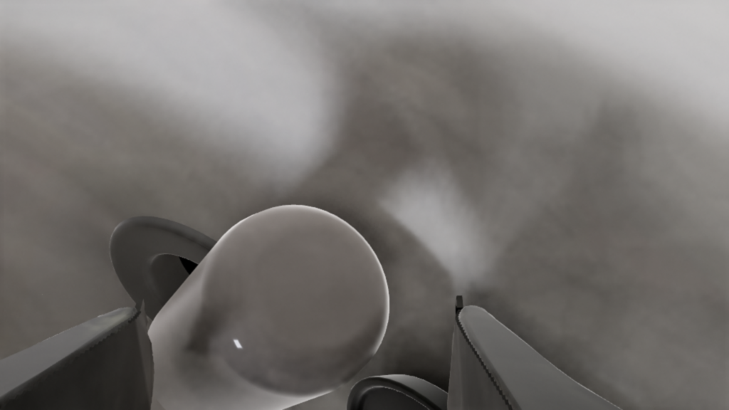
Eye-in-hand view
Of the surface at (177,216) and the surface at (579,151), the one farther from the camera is the surface at (177,216).
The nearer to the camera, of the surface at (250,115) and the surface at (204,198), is the surface at (250,115).
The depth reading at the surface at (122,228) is 156 mm.
